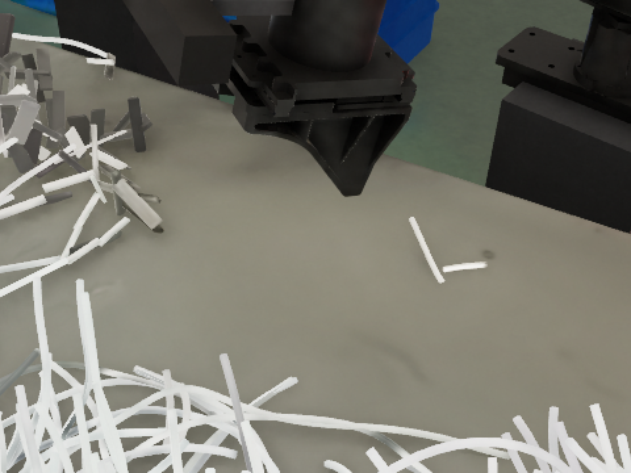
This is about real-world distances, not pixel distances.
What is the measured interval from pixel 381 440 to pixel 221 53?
9.43 inches

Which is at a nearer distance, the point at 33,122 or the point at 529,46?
the point at 33,122

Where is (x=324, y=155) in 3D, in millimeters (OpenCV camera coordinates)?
(5, -47, 547)

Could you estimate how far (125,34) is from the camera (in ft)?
3.657

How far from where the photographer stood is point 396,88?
502mm

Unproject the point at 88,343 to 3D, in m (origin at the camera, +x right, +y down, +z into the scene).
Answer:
(-0.122, 0.058, 0.508)

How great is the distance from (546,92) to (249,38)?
41.4 centimetres

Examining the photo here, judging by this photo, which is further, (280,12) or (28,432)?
(280,12)

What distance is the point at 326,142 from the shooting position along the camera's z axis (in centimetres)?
54.0

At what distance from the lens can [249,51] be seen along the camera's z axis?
496 mm

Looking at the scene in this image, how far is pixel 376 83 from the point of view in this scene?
49.4 cm

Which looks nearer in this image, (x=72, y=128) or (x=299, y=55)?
(x=299, y=55)

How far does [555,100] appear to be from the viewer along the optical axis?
0.825 metres

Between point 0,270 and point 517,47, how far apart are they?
49.5 centimetres

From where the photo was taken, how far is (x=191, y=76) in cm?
43.0

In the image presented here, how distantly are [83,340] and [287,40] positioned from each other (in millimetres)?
201

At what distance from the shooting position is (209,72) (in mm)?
433
